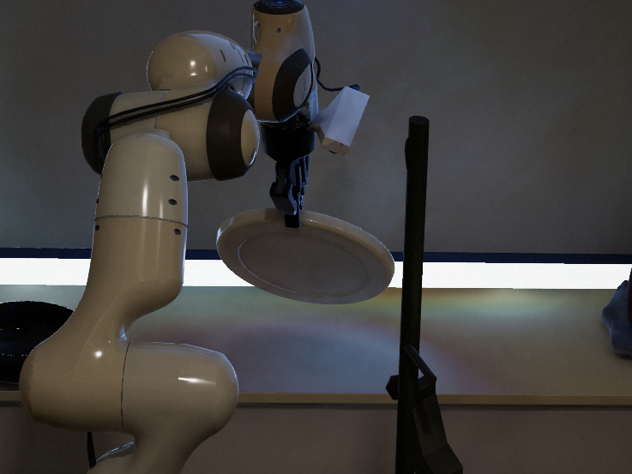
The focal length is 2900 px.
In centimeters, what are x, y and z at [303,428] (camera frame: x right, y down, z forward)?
(-1.7, 27.9, 422.6)

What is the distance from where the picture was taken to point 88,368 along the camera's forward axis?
3344 mm

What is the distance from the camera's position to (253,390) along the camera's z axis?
13.740ft

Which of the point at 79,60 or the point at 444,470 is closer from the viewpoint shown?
the point at 444,470

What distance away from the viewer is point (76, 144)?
14.571 feet

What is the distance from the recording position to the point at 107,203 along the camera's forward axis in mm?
3386

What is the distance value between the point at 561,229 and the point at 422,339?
0.315m

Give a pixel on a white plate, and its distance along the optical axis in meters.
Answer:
(352,272), 4.210 meters

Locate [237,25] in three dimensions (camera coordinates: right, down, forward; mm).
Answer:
(-117, -319, 4363)

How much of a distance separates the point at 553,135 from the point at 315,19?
410 millimetres

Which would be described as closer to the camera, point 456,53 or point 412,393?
point 412,393

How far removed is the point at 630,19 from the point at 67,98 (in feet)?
2.822

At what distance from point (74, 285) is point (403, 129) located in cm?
56.9

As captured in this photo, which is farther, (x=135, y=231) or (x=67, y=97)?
(x=67, y=97)

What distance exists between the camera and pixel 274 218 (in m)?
4.113

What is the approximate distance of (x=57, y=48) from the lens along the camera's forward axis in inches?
172.41

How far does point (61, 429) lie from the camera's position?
4225 millimetres

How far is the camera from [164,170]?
133.41 inches
